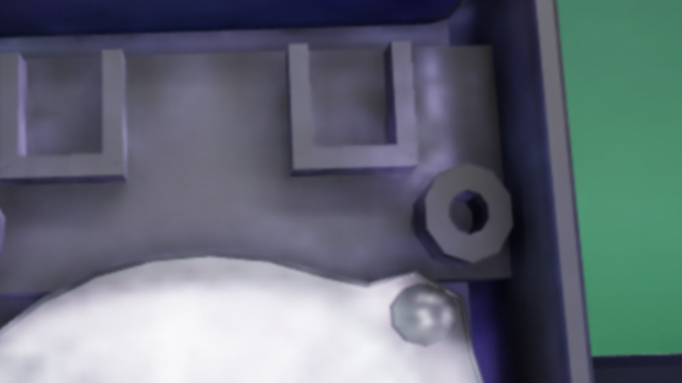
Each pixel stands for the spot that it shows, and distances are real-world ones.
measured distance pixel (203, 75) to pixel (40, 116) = 1.5 cm
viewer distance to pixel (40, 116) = 9.3 cm
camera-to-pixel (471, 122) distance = 9.8 cm
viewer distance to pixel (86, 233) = 9.2 cm
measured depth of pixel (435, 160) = 9.7 cm
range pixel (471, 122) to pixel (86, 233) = 3.6 cm
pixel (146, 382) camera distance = 8.8 cm
